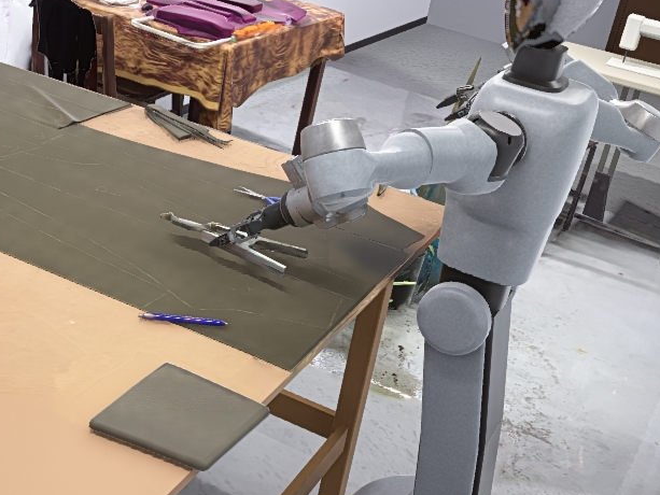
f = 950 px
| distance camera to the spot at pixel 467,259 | 1.81 meters |
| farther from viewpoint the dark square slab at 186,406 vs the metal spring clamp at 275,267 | the metal spring clamp |
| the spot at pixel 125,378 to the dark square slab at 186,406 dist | 0.13 meters |
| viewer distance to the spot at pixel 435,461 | 1.97 meters |
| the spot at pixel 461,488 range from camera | 1.97 meters |
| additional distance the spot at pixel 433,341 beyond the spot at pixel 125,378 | 0.39 meters |
